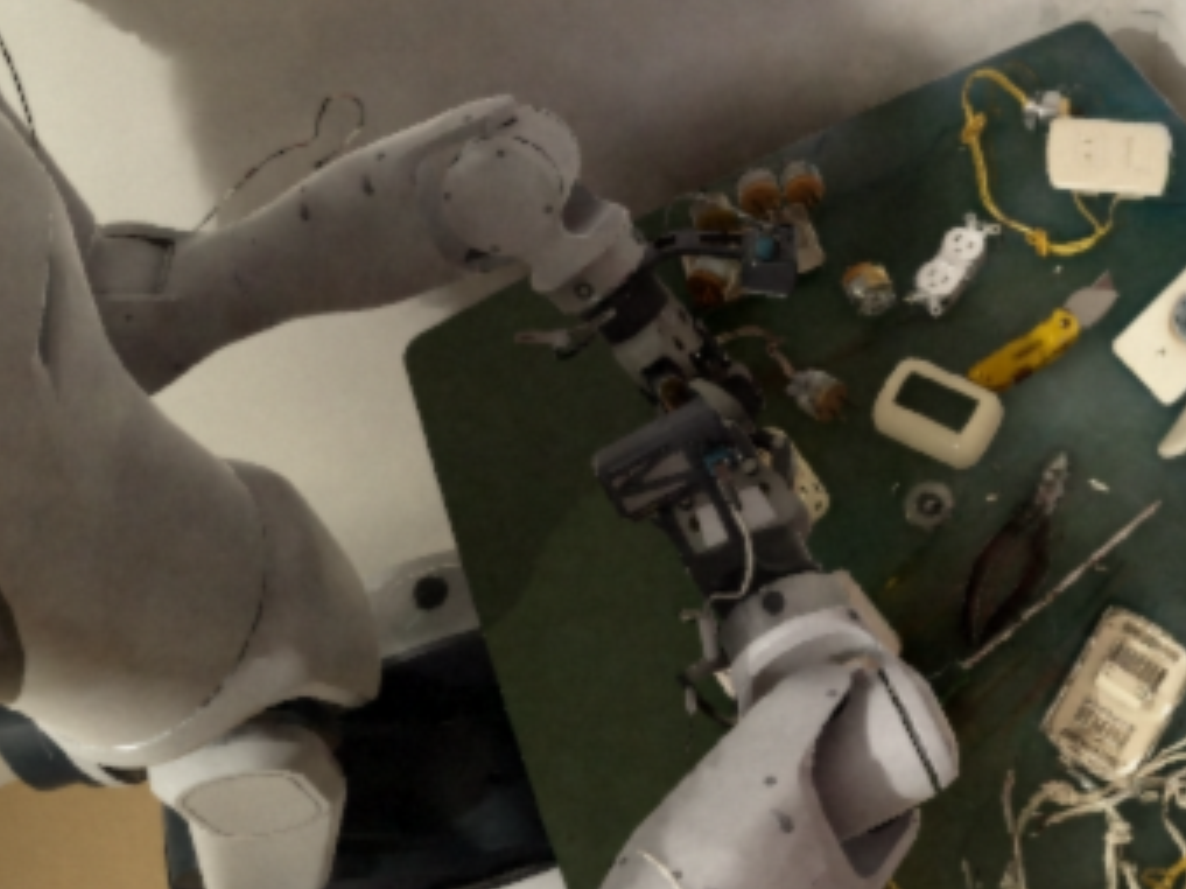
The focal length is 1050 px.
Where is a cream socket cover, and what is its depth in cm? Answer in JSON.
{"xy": [900, 428], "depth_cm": 77.7}
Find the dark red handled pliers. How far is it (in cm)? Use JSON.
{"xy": [1005, 614], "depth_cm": 70.0}
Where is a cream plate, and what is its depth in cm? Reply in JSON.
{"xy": [1145, 337], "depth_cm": 74.1}
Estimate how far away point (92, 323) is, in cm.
49.7
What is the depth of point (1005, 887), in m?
0.62
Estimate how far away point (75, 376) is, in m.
0.45
